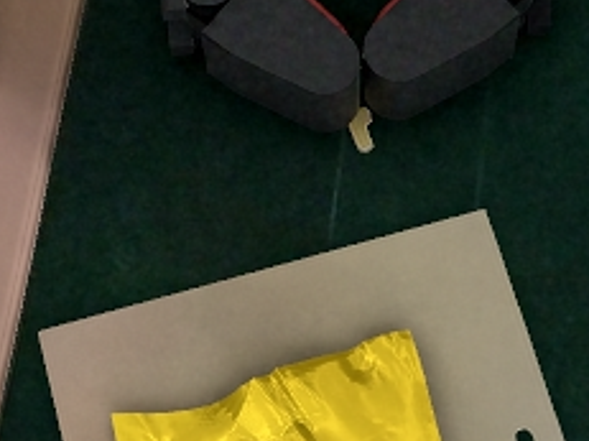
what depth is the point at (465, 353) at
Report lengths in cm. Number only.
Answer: 68.4
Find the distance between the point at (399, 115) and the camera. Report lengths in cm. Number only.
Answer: 71.6
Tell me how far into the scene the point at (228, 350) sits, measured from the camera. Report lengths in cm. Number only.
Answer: 68.8
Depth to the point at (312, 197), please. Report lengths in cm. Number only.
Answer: 71.1
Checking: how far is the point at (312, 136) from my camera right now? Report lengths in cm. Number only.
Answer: 72.1
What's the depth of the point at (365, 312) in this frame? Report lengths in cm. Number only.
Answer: 69.2
